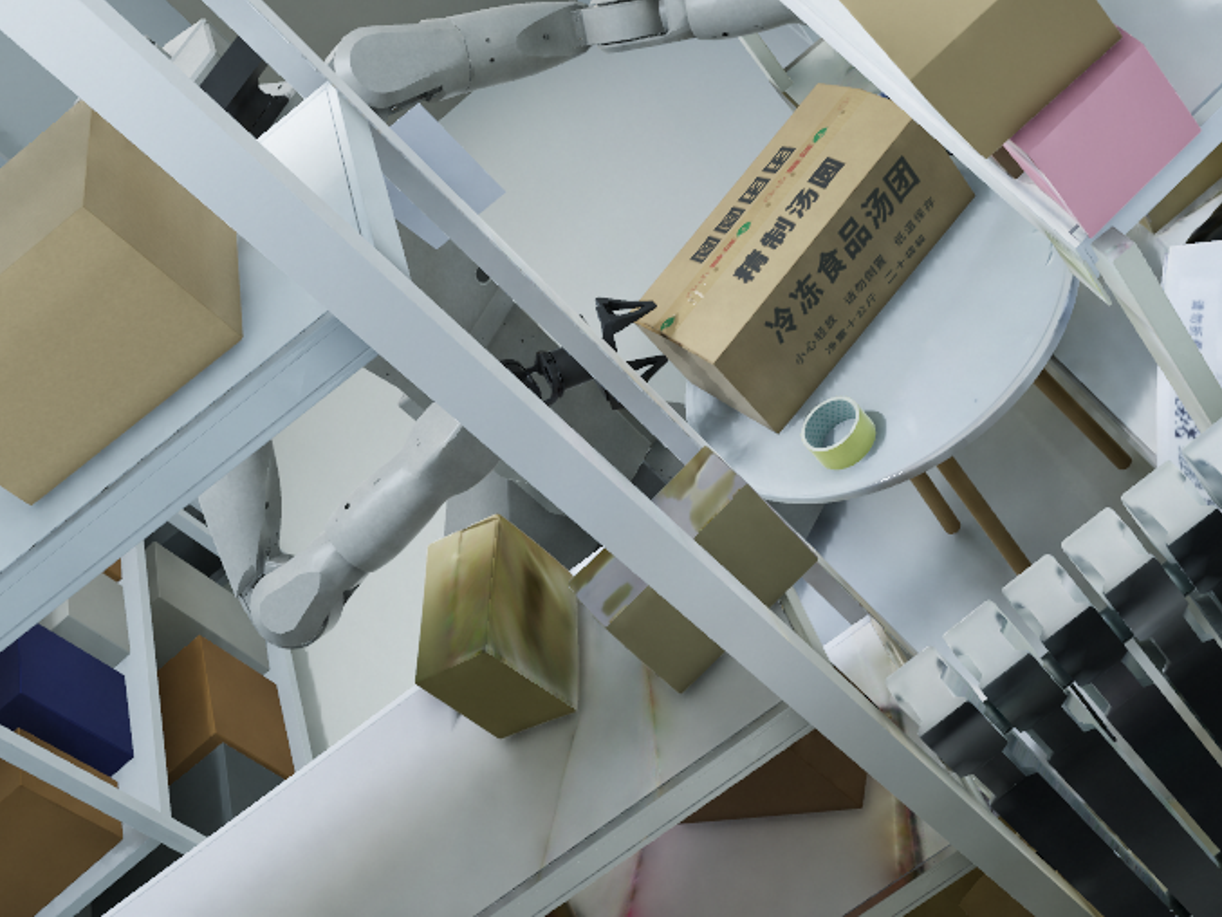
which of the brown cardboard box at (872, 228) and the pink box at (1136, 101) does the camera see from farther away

The brown cardboard box is further.

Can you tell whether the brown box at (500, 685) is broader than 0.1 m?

yes

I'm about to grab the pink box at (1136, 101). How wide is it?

Approximately 0.14 m.

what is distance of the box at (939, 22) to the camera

Roughly 1.26 m from the viewpoint.

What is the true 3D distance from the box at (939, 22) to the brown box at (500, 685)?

About 0.85 m.

